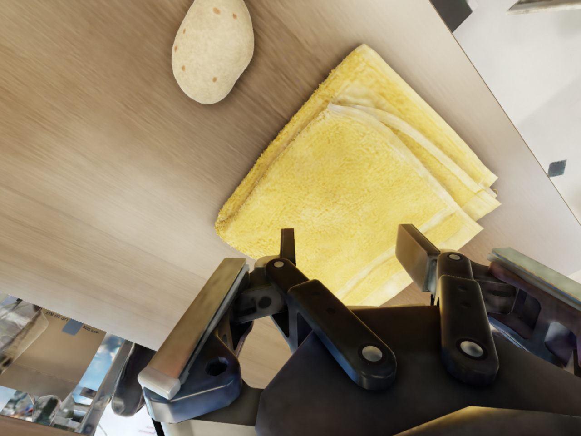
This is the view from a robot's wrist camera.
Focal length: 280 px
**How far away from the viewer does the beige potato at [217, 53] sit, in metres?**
0.150 m

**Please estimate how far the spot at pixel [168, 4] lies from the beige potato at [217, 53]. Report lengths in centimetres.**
5.2 cm

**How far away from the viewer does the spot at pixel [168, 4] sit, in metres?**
0.165 m

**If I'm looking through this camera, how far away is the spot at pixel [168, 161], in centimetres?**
22.2 cm

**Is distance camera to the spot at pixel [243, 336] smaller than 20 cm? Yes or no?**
yes

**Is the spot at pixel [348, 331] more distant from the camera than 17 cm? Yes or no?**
no

